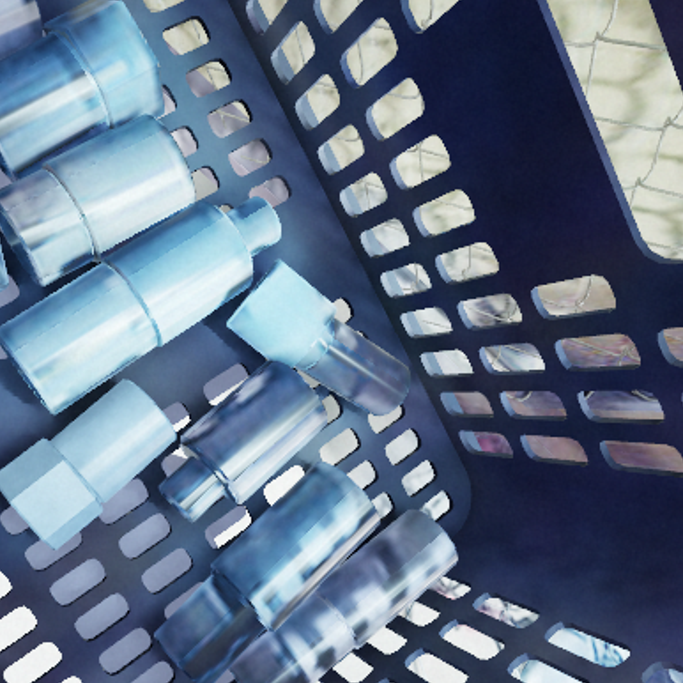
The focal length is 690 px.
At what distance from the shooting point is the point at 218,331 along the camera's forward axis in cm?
26.2

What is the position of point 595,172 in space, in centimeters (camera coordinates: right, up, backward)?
(6.4, 4.2, -19.2)

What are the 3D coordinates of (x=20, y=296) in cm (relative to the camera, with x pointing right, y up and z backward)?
(-11.1, 1.6, -23.0)

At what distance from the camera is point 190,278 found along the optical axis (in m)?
0.23

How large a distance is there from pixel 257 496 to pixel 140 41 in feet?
0.53

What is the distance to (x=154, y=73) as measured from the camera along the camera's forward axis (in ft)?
0.74

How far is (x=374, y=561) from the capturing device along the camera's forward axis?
263mm

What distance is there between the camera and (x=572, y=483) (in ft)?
0.85

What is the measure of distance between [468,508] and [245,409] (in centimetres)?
12.8

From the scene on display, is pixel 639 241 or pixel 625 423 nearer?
pixel 639 241

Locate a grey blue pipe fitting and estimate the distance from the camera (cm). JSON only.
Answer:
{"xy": [115, 453], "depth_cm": 21.4}

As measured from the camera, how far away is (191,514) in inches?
8.99

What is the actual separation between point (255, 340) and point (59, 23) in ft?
0.38

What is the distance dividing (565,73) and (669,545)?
0.484 ft

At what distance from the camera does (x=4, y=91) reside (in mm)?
204

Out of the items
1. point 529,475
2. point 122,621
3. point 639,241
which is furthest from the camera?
point 529,475

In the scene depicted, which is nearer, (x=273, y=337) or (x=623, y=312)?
(x=623, y=312)

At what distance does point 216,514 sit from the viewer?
0.26 m
